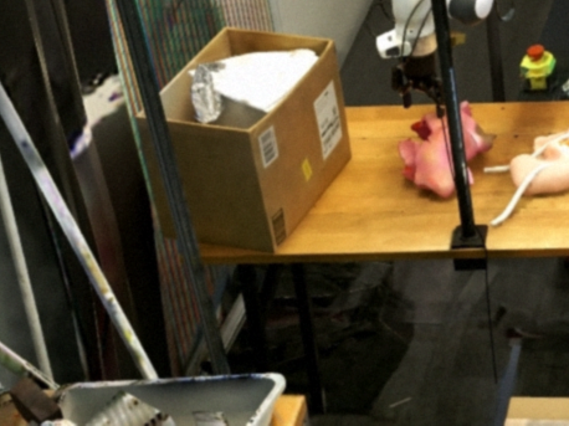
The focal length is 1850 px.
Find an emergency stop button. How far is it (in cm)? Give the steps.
Position in the image: (541, 61)
Edges: (538, 45), (538, 92)
Span in the image = 92 - 45 = 47 px
Actual span ≈ 12.1 cm
Distance from the camera = focal length · actual span / span in the image = 1850 · 12.1 / 47 = 476.3 cm
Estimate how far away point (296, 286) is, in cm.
465.4
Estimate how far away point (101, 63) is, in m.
3.98
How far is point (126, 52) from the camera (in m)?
4.46
